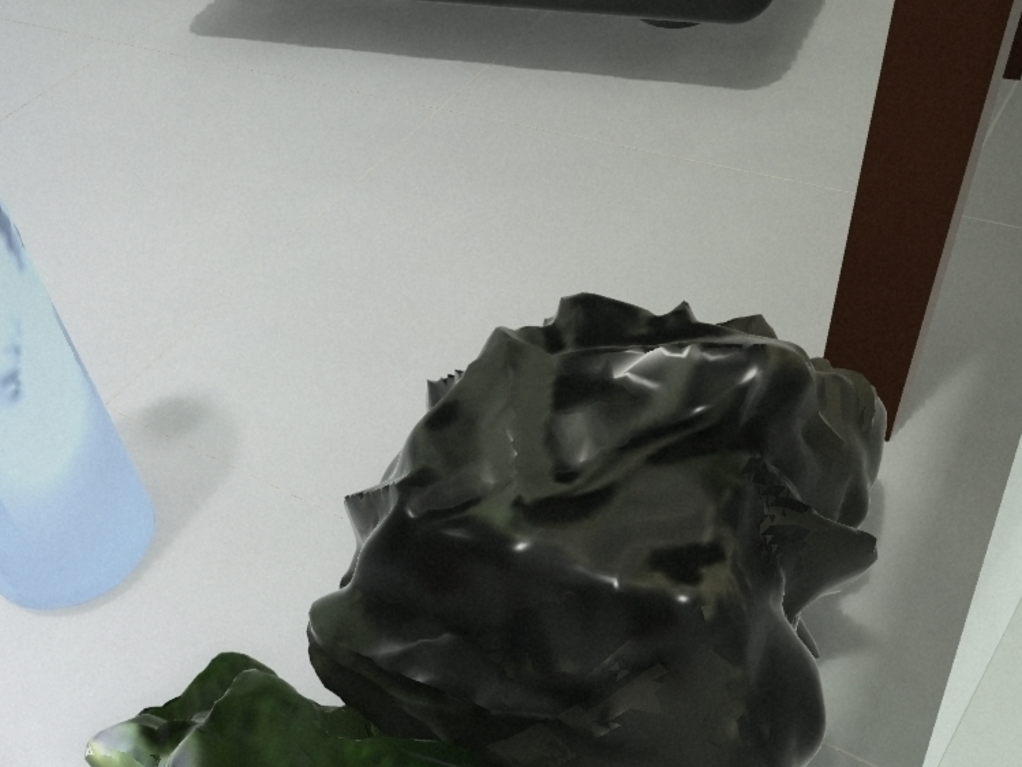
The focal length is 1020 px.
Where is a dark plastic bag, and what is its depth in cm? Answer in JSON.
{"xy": [625, 651], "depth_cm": 28.5}
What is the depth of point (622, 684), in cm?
29.0
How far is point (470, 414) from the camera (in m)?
0.337
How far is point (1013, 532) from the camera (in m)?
0.148
